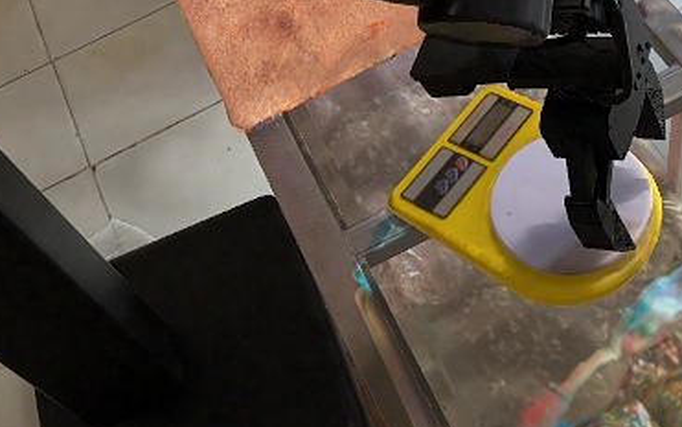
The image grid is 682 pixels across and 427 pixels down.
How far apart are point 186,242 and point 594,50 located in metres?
1.378

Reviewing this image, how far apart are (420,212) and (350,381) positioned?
88.1 cm

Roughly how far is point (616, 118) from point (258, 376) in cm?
118.5

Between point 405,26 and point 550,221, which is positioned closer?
point 550,221

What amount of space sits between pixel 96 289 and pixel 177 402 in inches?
13.75

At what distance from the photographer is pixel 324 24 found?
1.065 metres

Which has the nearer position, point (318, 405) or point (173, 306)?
point (318, 405)

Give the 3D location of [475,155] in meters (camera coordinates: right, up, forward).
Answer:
(0.128, 0.055, 0.908)

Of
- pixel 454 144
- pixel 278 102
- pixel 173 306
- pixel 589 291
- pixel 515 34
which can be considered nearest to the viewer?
pixel 515 34

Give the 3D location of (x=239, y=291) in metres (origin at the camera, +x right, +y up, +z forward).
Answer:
(-0.189, -0.147, 1.845)

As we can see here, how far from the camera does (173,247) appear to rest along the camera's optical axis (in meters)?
1.937

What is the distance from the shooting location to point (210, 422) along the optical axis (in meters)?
1.720

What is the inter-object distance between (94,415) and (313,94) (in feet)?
3.043

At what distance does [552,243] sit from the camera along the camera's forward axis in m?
0.822

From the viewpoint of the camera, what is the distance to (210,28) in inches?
43.30

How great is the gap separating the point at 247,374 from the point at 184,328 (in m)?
0.166

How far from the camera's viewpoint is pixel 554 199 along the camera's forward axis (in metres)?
0.844

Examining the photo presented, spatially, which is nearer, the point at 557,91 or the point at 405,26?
the point at 557,91

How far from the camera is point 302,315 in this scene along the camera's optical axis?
1.784 meters

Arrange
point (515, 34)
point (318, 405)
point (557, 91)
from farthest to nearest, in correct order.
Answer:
point (318, 405) > point (557, 91) > point (515, 34)

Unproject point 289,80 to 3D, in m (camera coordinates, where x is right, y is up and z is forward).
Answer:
(-0.054, 0.142, 1.034)

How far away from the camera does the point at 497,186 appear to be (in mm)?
865

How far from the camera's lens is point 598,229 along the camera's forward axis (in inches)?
27.58
